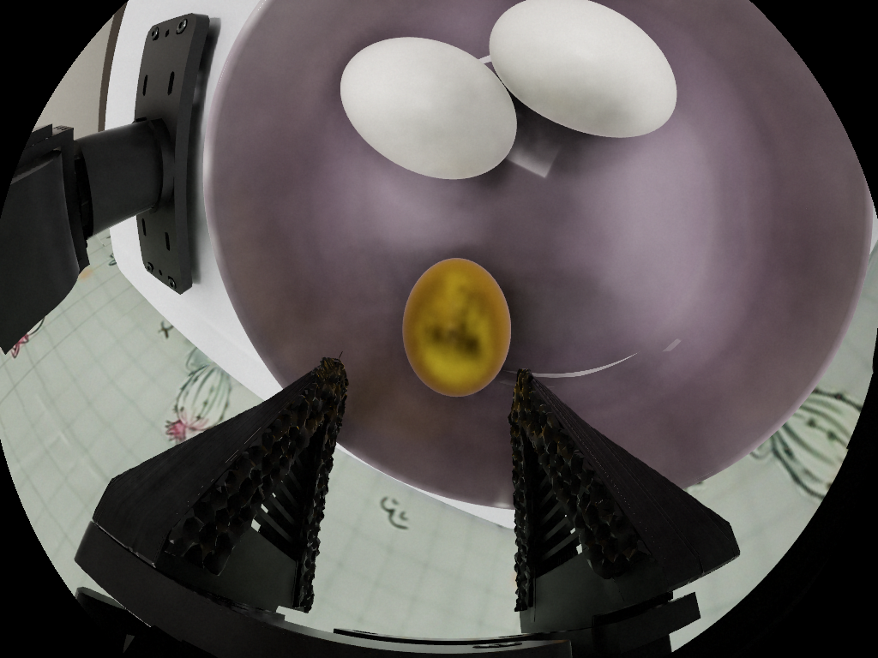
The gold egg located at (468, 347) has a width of 4.0 centimetres.
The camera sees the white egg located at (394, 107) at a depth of 6.6 centimetres.
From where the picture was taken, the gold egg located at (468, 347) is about 10.5 centimetres away.
